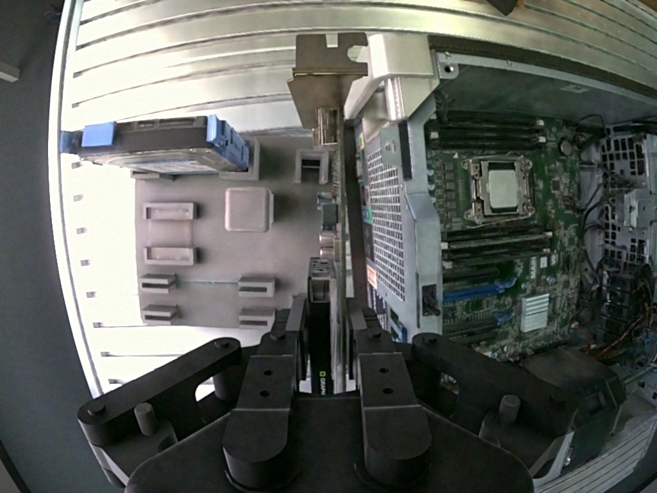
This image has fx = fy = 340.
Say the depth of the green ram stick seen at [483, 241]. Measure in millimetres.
About 337 millimetres.
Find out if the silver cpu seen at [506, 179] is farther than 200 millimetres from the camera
Yes.
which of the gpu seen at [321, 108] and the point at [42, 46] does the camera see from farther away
The point at [42, 46].
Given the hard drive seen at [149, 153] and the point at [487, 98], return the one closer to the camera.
The hard drive seen at [149, 153].
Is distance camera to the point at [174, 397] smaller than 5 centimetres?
No.
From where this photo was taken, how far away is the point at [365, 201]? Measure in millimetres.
About 326 millimetres.
